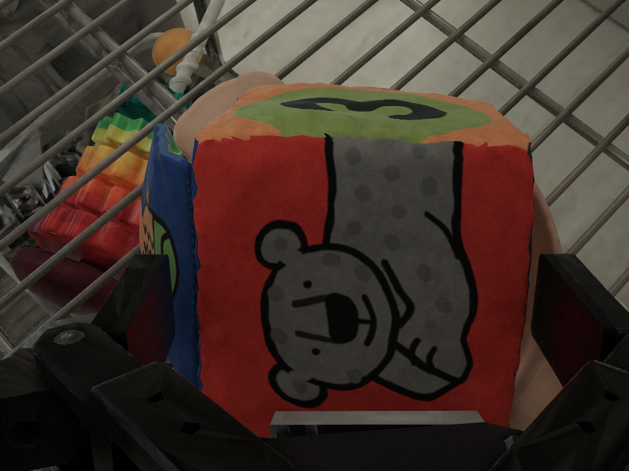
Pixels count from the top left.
The distance from the camera to pixel [39, 108] is 29 centimetres.
The distance from the camera to pixel [110, 136] is 70 centimetres.
The distance from the camera to pixel [282, 375] is 16 centimetres.
